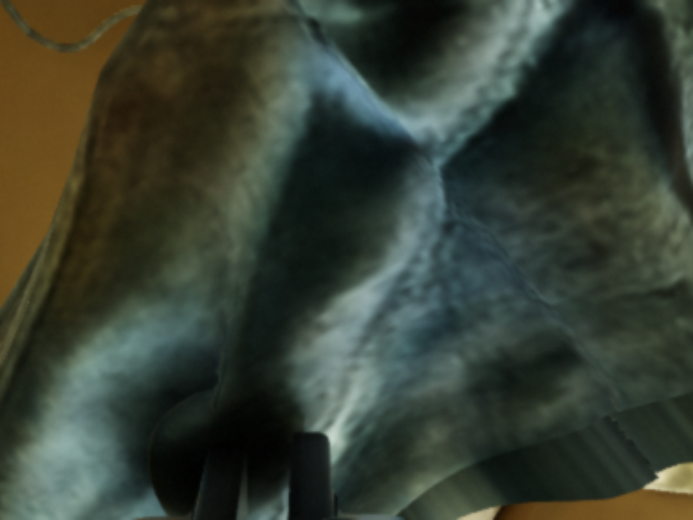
In camera coordinates, the surface at [367, 273] has a depth of 16.9 cm.
The camera is separated from the surface at [686, 306] by 17.0 cm.
Between the surface at [544, 333] and the surface at [51, 212], the lens is nearest to the surface at [544, 333].
Measured point to point, the surface at [367, 273] and the surface at [619, 287] are 4.1 cm apart.
The estimated distance from the surface at [457, 177] to the surface at [686, 306] is 4.4 cm.
Along the camera's viewing axis, the surface at [601, 320] is 17.4 cm out.
